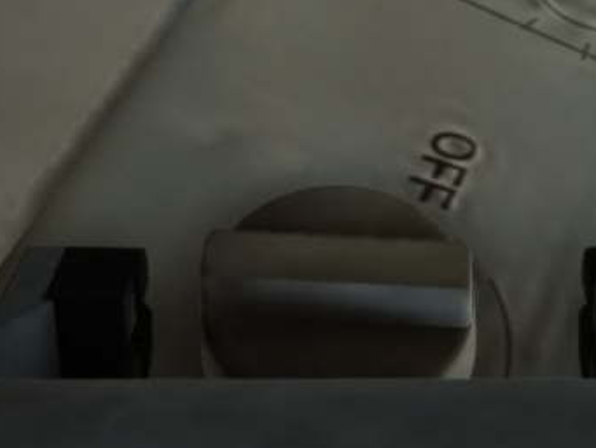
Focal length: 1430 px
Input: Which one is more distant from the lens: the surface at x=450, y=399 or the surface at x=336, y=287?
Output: The surface at x=336, y=287
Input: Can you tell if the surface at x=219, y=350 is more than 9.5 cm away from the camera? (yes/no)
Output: Yes
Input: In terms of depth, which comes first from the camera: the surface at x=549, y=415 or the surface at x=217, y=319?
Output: The surface at x=549, y=415
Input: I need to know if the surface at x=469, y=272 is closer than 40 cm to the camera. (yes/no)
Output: Yes
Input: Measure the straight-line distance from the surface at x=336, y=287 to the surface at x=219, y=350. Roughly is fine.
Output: Roughly 2 cm
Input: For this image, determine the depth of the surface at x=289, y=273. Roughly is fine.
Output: Roughly 18 cm
